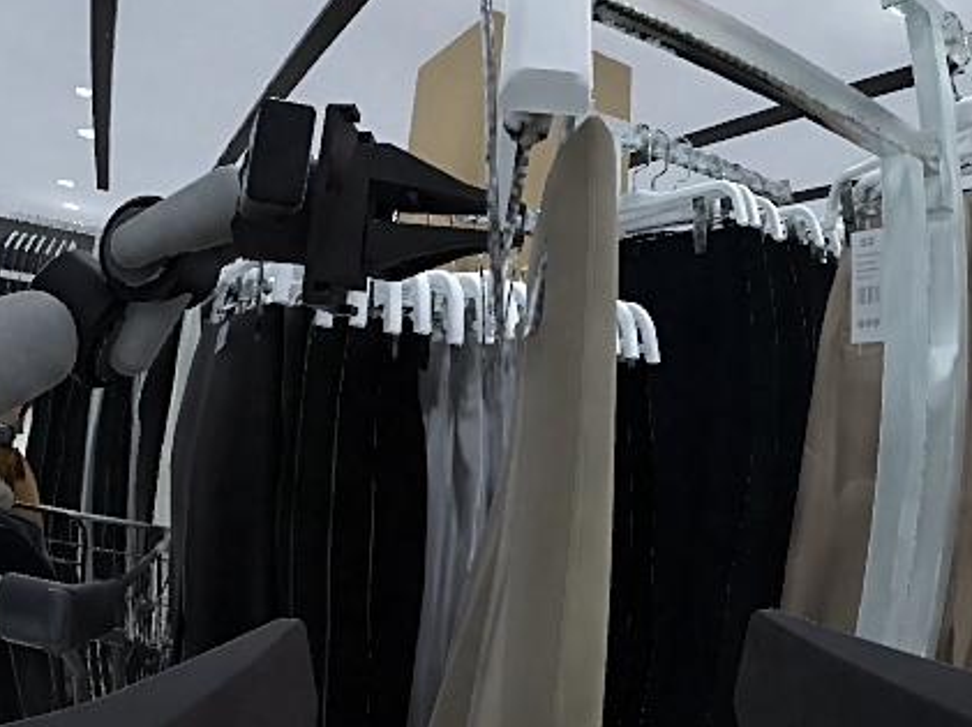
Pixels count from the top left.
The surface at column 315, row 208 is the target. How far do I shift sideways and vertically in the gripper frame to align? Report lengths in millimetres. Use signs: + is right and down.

-88, -41

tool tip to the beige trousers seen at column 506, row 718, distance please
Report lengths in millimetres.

21

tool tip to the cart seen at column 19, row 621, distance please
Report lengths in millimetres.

291

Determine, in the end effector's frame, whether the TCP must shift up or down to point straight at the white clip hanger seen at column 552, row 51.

up

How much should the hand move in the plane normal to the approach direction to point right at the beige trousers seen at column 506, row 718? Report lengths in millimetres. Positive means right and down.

-2, 18

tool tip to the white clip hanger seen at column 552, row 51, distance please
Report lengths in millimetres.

70

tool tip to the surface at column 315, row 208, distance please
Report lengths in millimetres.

280

